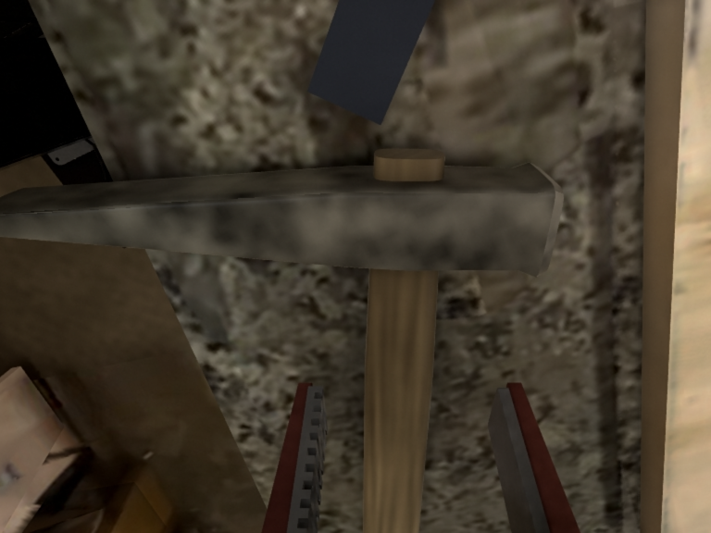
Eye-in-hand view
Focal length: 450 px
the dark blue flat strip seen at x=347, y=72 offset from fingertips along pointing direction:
6 centimetres
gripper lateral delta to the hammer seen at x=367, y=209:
1 centimetre to the left
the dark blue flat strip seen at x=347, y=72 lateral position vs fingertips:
2 centimetres to the left
